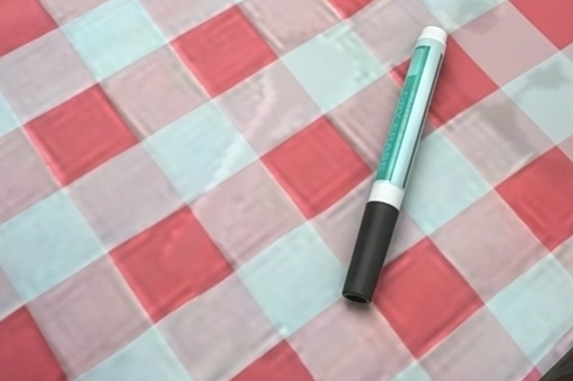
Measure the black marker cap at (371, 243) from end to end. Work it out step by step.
Physical size ≈ 4.6 cm
Edge pixels: (354, 302), (384, 202)
Size in pixels = sqrt((384 - 354)^2 + (302 - 202)^2) = 104 px
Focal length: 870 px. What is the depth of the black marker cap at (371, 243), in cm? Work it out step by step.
Depth = focal length * physical size / size in pixels = 870 * 4.6 / 104 = 38.5 cm
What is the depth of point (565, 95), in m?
0.443
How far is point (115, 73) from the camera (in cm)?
43.3
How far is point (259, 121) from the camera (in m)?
0.426
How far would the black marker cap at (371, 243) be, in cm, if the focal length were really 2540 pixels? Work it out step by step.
Depth = focal length * physical size / size in pixels = 2540 * 4.6 / 104 = 112.3 cm
